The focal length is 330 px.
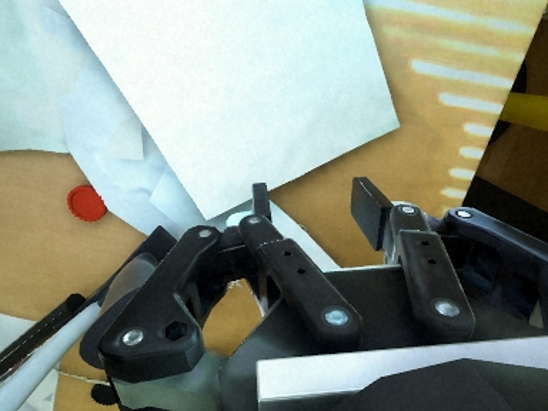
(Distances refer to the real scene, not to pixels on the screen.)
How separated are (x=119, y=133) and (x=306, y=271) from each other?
21.6cm

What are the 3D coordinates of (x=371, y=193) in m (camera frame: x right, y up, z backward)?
(0.043, 0.005, -0.148)

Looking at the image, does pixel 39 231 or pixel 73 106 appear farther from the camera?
pixel 39 231

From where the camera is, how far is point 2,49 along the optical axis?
8.64 inches

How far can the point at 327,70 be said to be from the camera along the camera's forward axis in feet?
0.733

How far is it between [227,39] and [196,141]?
0.069 metres

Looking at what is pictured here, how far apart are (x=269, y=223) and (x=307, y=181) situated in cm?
15.4

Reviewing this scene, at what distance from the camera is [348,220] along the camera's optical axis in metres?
0.284

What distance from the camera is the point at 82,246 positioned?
0.953 feet

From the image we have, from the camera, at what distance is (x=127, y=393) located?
75mm

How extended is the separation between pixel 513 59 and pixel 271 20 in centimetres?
17.2

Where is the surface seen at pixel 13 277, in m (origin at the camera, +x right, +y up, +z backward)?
(-0.248, -0.069, -0.303)

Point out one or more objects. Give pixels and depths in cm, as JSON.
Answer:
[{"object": "red disc", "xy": [79, 197], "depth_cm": 26.6}]

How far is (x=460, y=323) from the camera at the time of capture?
2.82 inches

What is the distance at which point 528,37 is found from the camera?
0.761 ft

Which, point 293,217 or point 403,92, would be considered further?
point 293,217

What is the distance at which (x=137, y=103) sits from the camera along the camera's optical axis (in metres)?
0.216

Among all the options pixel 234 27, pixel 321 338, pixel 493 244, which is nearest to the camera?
pixel 321 338
